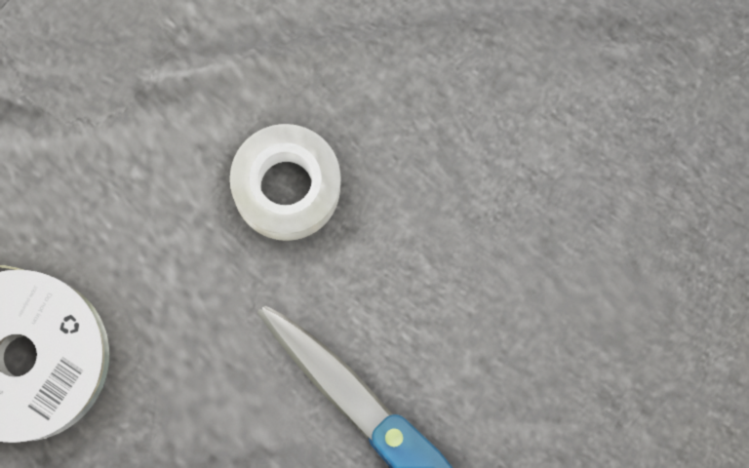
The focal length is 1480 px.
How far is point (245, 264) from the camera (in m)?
0.730
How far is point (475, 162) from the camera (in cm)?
74.1
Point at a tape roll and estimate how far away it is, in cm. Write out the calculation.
Location: (325, 187)
Edges: (285, 124), (285, 240)
Span in pixels = 240 − 124 = 116 px
Real span ≈ 5.7 cm
Distance from the camera = focal length × real span ÷ span in pixels = 1480 × 5.7 ÷ 116 = 72.7 cm
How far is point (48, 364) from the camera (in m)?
0.699
